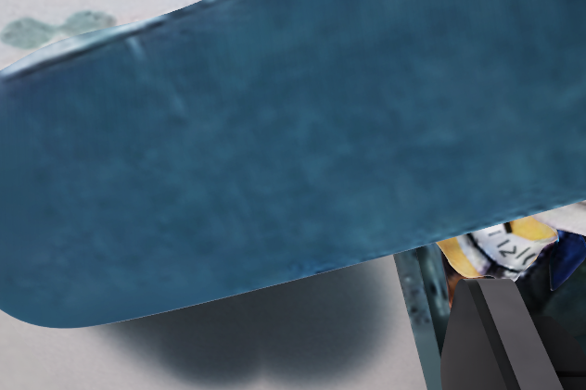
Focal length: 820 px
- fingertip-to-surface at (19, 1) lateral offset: left: 0.10 metres
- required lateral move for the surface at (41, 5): left
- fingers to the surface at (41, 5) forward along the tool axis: 0.28 metres
